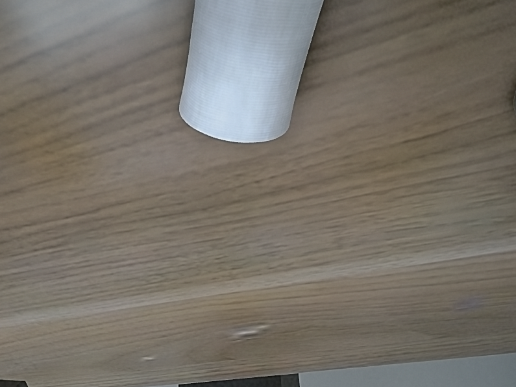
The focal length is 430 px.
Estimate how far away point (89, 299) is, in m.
0.25
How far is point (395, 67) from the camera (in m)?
0.14
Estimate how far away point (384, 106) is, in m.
0.15
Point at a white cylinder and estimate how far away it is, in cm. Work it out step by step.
Location: (230, 97)
Edge pixels: (192, 26), (309, 44)
Size in pixels = √((309 − 192)² + (44 − 26)²) = 118 px
Physical size ≈ 3.3 cm
Depth = focal length × physical size ÷ size in pixels = 430 × 3.3 ÷ 118 = 12.0 cm
